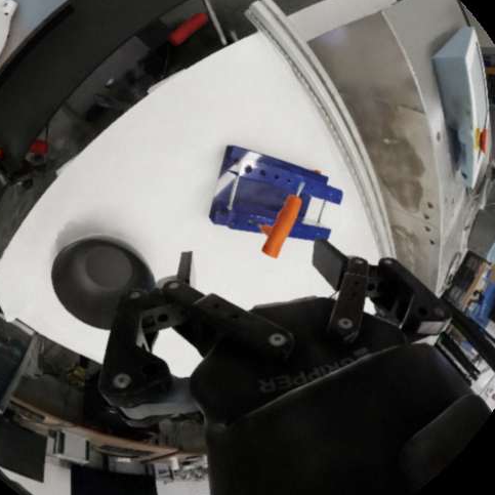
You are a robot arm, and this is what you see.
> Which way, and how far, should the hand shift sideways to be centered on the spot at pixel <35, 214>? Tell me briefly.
298 mm to the left, more or less.
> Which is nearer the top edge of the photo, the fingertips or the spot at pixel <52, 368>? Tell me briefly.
The fingertips are closer to the top edge than the spot at pixel <52, 368>.
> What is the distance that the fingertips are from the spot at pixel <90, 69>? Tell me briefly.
Approximately 351 mm.
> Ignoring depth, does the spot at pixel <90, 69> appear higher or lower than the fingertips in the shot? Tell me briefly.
In the shot, the spot at pixel <90, 69> appears higher than the fingertips.
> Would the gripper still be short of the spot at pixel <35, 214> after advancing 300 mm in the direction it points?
no
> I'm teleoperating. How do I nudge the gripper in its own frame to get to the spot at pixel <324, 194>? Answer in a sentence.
The move is 151 mm to the right, 10 mm up and 162 mm forward.
